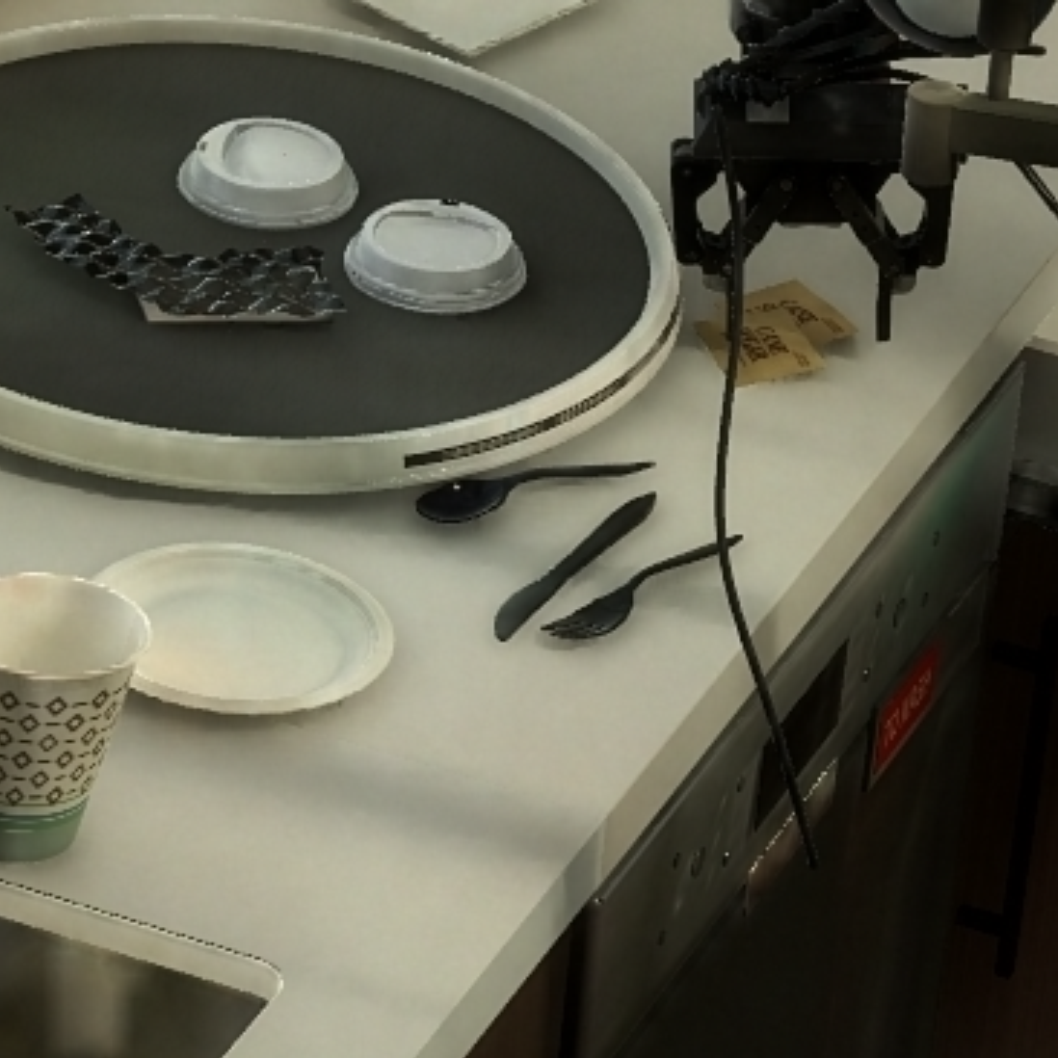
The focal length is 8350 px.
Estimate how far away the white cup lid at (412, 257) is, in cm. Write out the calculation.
Actual span ≈ 9.0 cm
Edges: (343, 257), (522, 257)
Span in the image = 522 - 343 = 179 px
Depth = focal length × actual span / span in the image = 8350 × 9.0 / 179 = 419.8 cm
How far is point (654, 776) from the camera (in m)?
3.882
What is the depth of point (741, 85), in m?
4.011
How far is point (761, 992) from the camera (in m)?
4.181
